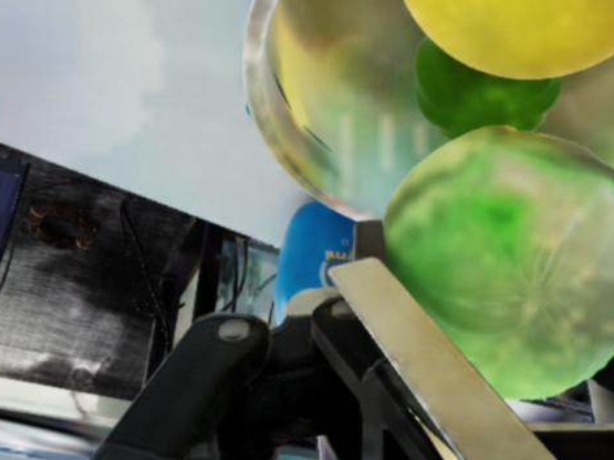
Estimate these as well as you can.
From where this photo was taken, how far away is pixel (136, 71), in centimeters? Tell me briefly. The range from the camera to pixel (136, 71) is 27.6 centimeters.
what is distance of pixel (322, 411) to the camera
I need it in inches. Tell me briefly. From where the picture was taken, pixel (322, 411) is about 4.6 inches away.
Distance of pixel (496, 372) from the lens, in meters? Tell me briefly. Pixel (496, 372) sits 0.140 meters from the camera.
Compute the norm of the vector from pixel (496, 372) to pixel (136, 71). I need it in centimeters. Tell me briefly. As the crow flies, pixel (496, 372) to pixel (136, 71) is 19.2 centimeters.
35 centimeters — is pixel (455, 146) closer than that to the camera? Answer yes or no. Yes
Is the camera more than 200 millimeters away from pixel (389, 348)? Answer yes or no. No
